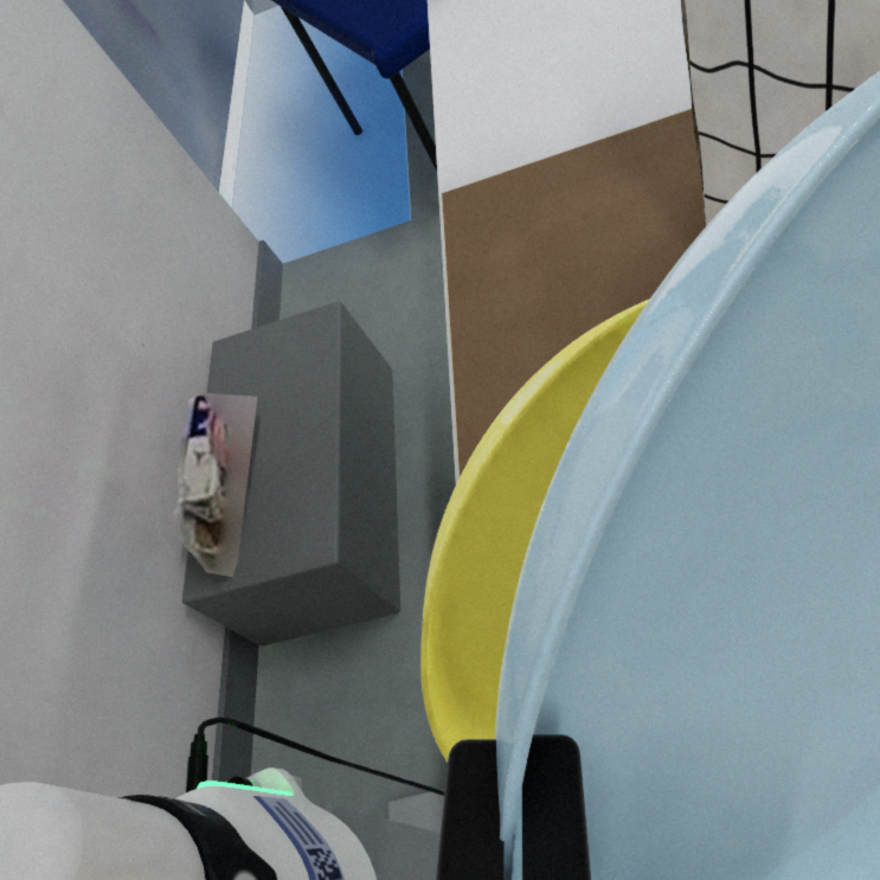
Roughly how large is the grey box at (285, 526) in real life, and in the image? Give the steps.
True span ≈ 53.1 cm
Opposite edges: (278, 320), (289, 639)
Apparent span = √((289 − 278)² + (639 − 320)²) = 319 px
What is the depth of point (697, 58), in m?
0.407
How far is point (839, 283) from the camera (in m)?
0.107
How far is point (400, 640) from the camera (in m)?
1.310
